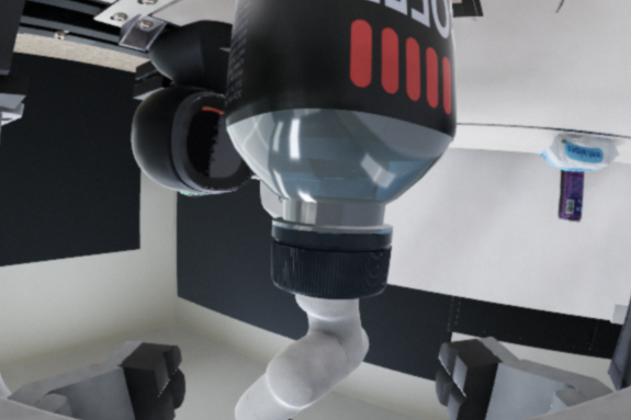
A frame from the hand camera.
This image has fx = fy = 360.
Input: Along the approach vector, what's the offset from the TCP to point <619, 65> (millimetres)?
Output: About 135 mm.
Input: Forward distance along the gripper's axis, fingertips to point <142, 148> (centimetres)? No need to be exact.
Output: Roughly 20 cm ahead of the tips.
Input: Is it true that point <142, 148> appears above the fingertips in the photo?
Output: Yes.
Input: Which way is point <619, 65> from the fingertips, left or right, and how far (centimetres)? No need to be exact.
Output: Just about 27 cm to the right.
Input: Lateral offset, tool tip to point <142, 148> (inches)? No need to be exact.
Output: Maybe 5 in to the left.
